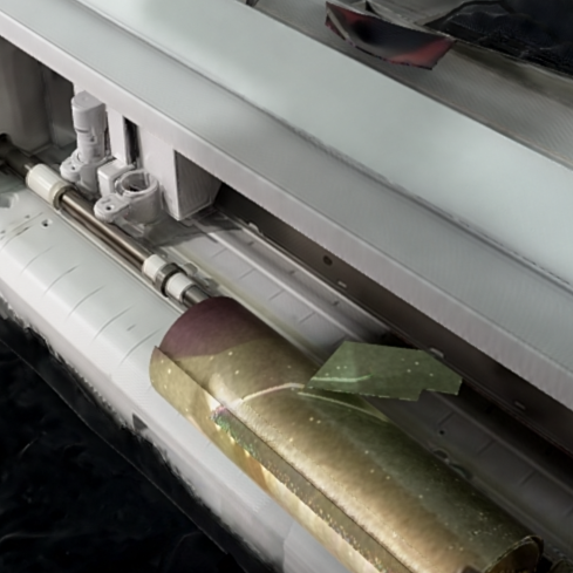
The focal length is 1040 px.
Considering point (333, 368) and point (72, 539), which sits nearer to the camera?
point (333, 368)

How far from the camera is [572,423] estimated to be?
39.5 centimetres

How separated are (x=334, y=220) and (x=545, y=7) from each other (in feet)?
1.556

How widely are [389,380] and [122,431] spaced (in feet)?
0.485

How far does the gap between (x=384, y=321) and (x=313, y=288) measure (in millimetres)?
48

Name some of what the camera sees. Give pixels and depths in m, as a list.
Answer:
- dark red scrap (360, 32): 0.446 m
- light grey cylinder (93, 111): 0.508 m

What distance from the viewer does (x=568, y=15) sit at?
0.756 meters

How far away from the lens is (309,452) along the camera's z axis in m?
0.365

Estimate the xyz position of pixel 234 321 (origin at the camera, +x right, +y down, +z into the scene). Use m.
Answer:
(-0.020, 0.014, 0.409)

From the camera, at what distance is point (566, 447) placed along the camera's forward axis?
0.404 metres

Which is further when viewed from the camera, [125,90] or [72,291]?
[72,291]

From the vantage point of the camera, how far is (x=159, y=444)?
17.74 inches

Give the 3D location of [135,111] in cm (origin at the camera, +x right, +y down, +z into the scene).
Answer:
(-6.4, -7.4, 43.8)

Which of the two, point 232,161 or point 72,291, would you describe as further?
point 72,291

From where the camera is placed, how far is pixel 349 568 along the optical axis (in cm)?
35.8

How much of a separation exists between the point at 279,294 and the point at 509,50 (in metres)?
0.345

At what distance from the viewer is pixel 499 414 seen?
43.2 cm

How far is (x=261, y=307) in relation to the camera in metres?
0.483
